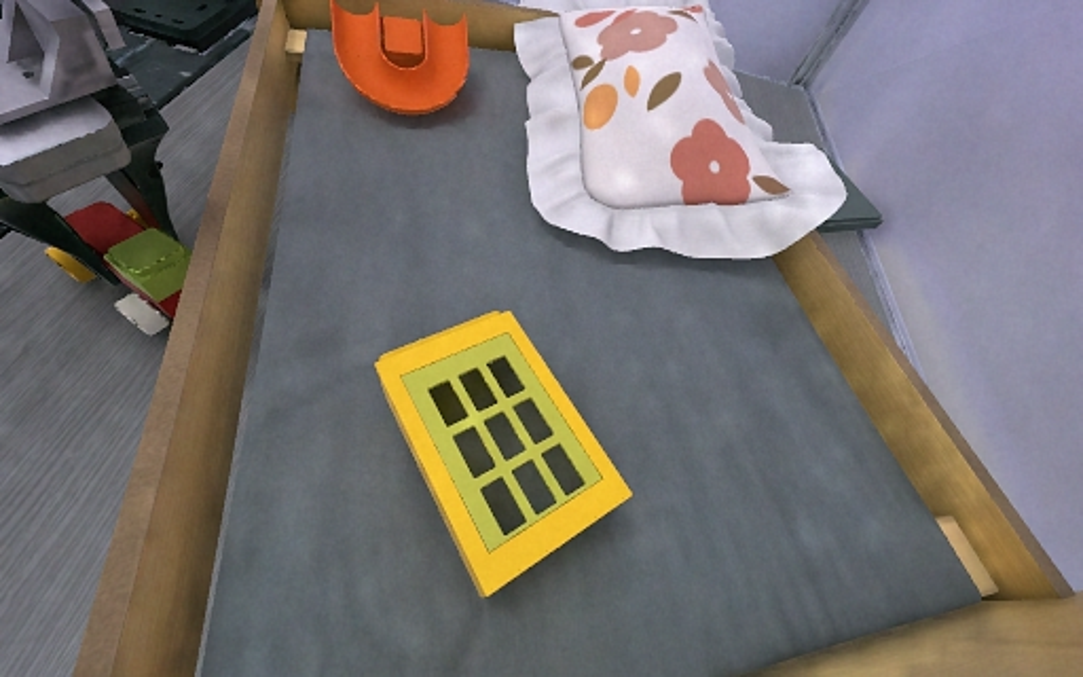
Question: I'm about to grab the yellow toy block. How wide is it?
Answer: About 6.5 cm across.

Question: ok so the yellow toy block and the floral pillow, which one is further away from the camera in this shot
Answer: It's the floral pillow.

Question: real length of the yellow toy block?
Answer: 9.7 cm.

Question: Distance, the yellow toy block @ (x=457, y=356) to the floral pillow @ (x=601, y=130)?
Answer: My estimate is 20.5 cm.

